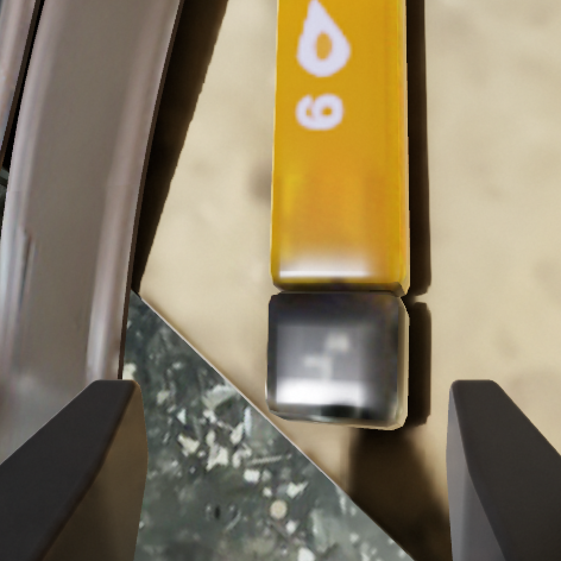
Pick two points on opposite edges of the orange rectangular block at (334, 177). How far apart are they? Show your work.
Real span ≈ 2.0 cm
Edges: (272, 177), (408, 179)
Apparent span = √((408 − 272)² + (179 − 177)²) = 136 px
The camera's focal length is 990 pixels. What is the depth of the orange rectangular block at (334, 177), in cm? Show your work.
Distance from the camera = focal length × real span / apparent span = 990 × 2.0 / 136 = 14.6 cm
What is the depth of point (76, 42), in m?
0.16
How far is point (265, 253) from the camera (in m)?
0.15
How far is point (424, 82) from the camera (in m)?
0.16
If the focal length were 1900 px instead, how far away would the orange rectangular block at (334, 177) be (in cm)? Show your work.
Distance from the camera = focal length × real span / apparent span = 1900 × 2.0 / 136 = 27.9 cm
